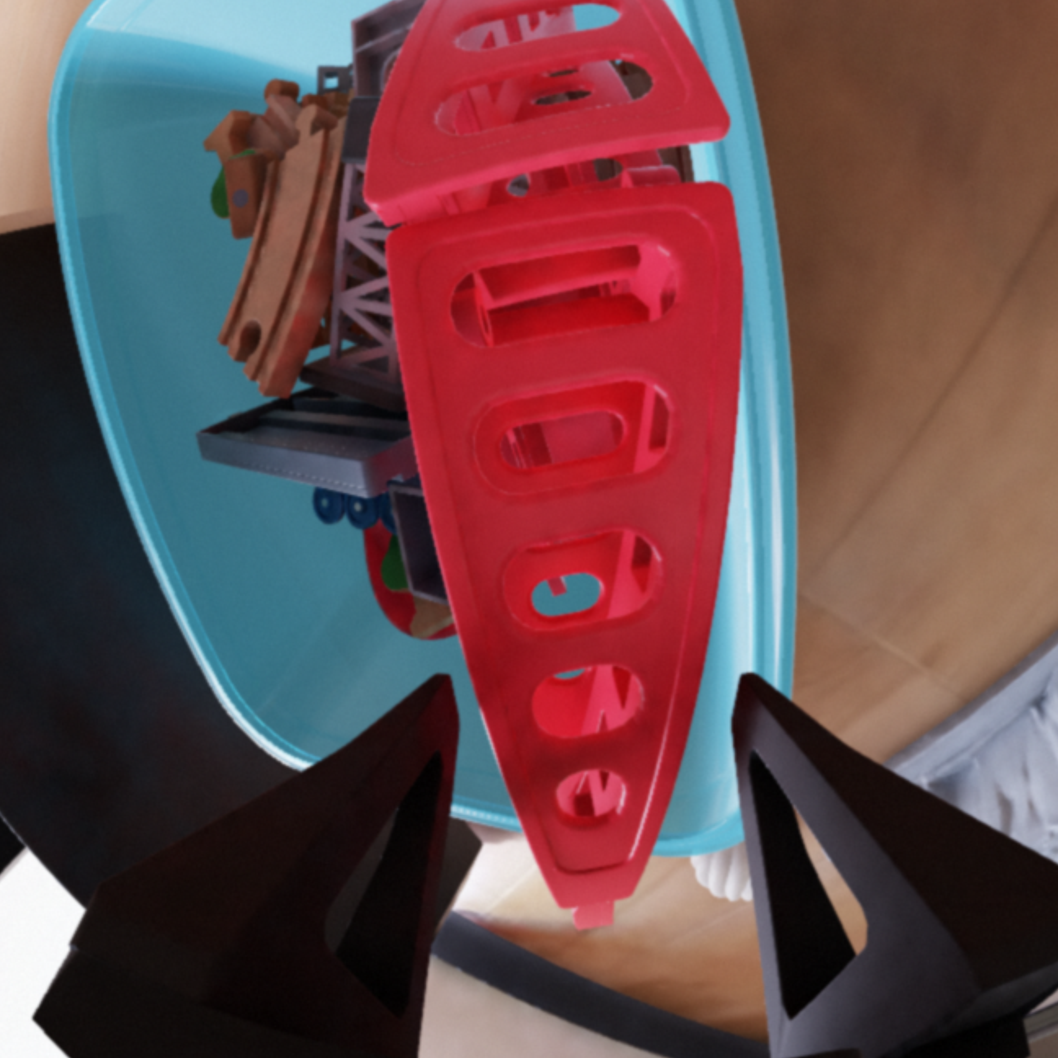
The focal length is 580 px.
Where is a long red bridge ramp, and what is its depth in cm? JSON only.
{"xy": [595, 782], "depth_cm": 12.2}
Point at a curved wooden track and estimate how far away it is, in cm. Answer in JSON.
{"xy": [275, 358], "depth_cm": 16.2}
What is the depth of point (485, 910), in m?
0.54
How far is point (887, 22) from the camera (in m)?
0.13
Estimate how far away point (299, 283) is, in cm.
15.5
